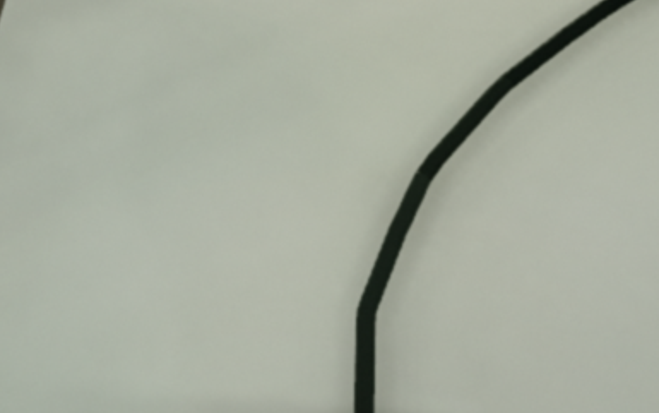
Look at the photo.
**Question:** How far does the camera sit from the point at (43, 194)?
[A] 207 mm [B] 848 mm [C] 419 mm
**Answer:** [A]

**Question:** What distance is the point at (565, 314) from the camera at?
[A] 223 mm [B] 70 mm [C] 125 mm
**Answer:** [C]

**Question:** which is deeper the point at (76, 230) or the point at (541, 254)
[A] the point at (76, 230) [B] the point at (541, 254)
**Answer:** [A]

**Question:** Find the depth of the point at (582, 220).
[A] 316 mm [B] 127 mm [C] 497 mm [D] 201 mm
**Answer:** [B]

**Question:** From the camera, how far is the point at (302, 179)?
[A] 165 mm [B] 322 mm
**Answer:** [A]

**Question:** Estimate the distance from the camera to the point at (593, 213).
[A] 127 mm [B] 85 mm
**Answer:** [A]

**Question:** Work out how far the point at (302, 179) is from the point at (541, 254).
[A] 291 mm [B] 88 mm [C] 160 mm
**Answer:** [B]

